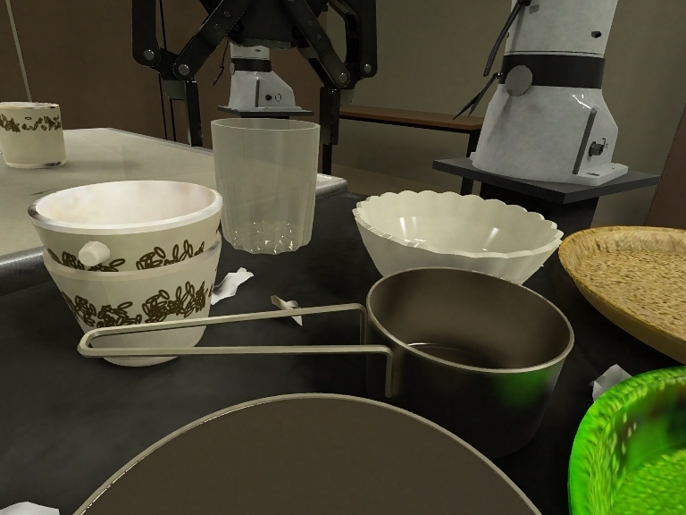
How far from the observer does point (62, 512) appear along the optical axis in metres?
0.117

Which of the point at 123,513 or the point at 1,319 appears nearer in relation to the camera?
the point at 123,513

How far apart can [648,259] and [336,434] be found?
313 mm

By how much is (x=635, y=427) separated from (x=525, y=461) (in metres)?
0.038

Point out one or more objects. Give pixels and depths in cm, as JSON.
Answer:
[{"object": "small measuring cup", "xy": [444, 329], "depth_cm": 19.8}, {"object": "clear drinking glass", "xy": [280, 197], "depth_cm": 27.0}, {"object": "paper scrap", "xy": [222, 290], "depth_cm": 23.5}, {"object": "small floral cup", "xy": [103, 210], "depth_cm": 18.8}]

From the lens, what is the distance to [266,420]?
0.099 metres

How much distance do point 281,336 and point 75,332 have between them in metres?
0.096

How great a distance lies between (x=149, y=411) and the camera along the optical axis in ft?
0.502

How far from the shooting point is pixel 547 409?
164 mm

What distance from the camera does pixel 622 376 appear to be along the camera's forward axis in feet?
0.553

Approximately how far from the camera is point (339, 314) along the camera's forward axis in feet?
0.730

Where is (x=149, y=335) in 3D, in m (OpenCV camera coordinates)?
(-0.075, 0.030, 0.164)

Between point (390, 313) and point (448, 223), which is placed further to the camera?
point (448, 223)

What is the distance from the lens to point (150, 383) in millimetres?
167

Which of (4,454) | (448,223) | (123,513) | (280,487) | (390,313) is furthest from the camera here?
(448,223)

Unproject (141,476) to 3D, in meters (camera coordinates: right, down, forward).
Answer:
(-0.040, 0.043, 0.083)

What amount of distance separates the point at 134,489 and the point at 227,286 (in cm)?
16.0

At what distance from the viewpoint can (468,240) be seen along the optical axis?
0.936ft
